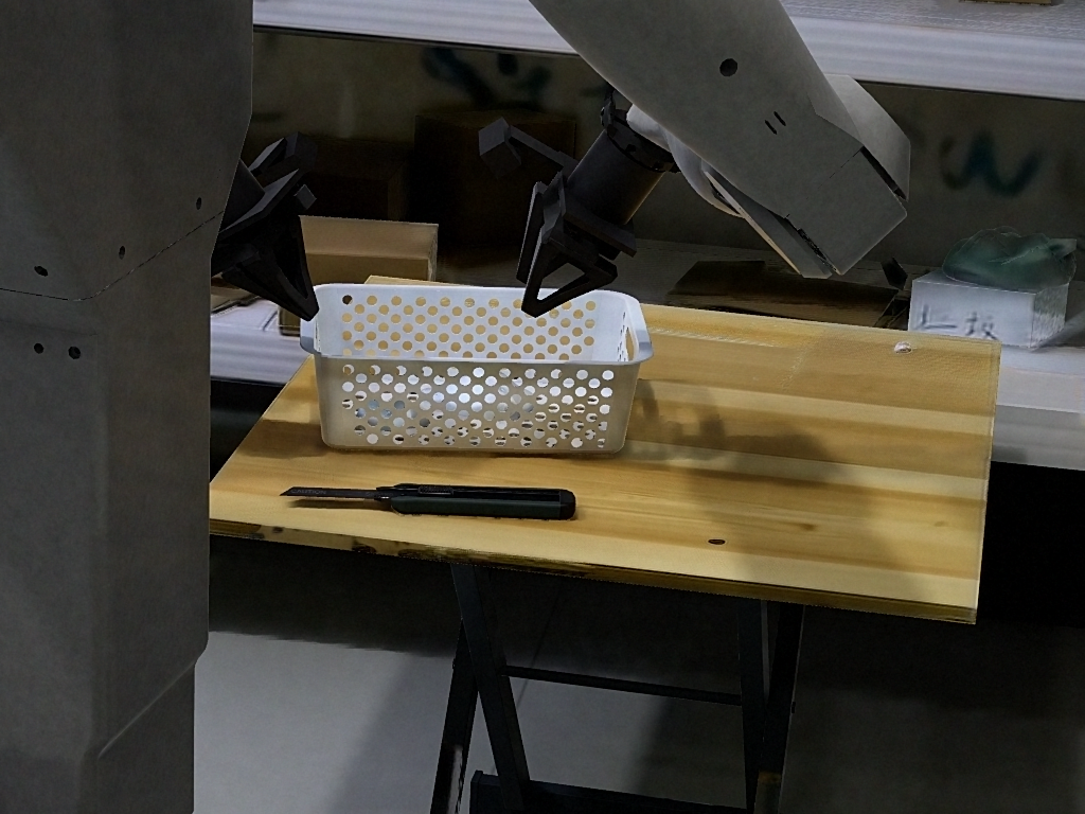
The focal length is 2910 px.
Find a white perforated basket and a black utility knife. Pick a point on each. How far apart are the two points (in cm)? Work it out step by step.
White perforated basket: at (612, 370), depth ≈ 232.6 cm
Black utility knife: at (558, 502), depth ≈ 223.9 cm
Difference in the image plane ≈ 11.2 cm
Depth difference = 232.6 − 223.9 = 8.7 cm
Distance = √(difference in the image plane² + depth difference²) = √(11.2² + 8.7²) = 14.2 cm
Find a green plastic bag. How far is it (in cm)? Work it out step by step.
Position in the image: (1009, 262)
Opposite edges: (949, 251), (1075, 264)
Size in pixels = √((1075 − 949)² + (264 − 251)²) = 127 px
Real size ≈ 12.6 cm
Depth = focal length × real size ÷ size in pixels = 2910 × 12.6 ÷ 127 = 288.7 cm
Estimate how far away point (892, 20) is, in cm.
266.7
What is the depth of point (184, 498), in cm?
180.4
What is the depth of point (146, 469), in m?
1.74
